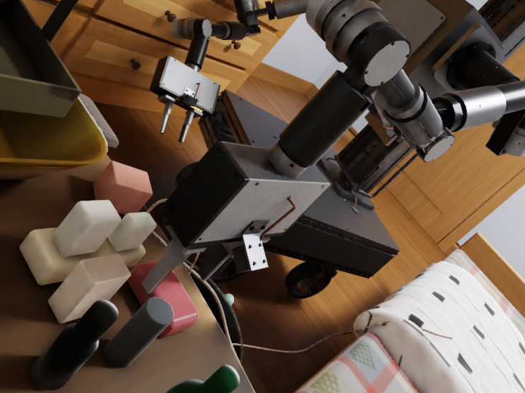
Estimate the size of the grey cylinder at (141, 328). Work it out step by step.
Real size: about 7.1 cm
Edge pixels: (110, 362), (167, 302)
Size in pixels = sqrt((167 - 110)^2 + (362 - 302)^2) = 83 px
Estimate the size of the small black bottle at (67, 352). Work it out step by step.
Real size: about 8.5 cm
Edge pixels: (38, 385), (112, 303)
Size in pixels = sqrt((112 - 38)^2 + (385 - 303)^2) = 110 px
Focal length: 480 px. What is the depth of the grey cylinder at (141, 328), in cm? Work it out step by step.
Depth = focal length * real size / size in pixels = 480 * 7.1 / 83 = 41.1 cm
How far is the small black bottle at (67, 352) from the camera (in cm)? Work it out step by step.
Depth = focal length * real size / size in pixels = 480 * 8.5 / 110 = 37.1 cm
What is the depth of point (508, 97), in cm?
85.6
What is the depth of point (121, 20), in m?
1.42
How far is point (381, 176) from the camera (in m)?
1.55
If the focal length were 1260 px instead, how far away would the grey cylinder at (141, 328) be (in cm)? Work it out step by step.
Depth = focal length * real size / size in pixels = 1260 * 7.1 / 83 = 107.8 cm
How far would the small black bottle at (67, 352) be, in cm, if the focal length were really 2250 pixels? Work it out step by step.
Depth = focal length * real size / size in pixels = 2250 * 8.5 / 110 = 173.9 cm
